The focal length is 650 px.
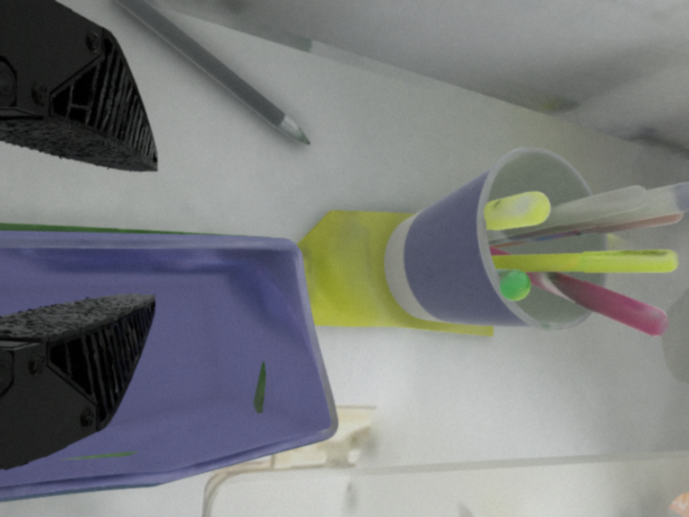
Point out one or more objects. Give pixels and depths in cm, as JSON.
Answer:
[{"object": "green marker", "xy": [521, 286], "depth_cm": 27.0}, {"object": "thin grey pen", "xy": [271, 114], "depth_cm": 33.9}, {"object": "yellow marker", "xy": [500, 215], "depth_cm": 26.1}, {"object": "pink marker", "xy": [627, 311], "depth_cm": 28.1}]

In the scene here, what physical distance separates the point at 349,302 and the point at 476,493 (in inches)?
5.59

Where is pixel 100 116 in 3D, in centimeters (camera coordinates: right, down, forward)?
(-5.7, -3.4, 15.3)

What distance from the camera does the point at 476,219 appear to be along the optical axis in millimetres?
281

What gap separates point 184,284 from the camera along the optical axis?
306mm

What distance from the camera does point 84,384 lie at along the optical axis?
0.151 m

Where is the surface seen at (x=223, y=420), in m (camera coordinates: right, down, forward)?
(-0.052, 0.069, 0.277)

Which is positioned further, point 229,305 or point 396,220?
point 396,220

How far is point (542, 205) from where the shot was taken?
241 mm

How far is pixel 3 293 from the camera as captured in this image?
269mm

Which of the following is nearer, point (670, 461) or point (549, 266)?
point (549, 266)

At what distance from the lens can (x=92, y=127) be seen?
14.7cm

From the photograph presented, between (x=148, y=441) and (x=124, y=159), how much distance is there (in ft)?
0.444

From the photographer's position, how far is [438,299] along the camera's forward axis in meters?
0.323

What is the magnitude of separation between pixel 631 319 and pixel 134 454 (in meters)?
0.214

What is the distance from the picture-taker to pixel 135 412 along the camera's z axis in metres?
0.288

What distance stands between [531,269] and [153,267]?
17.8 cm

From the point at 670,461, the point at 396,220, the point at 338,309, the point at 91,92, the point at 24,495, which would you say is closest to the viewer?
the point at 91,92
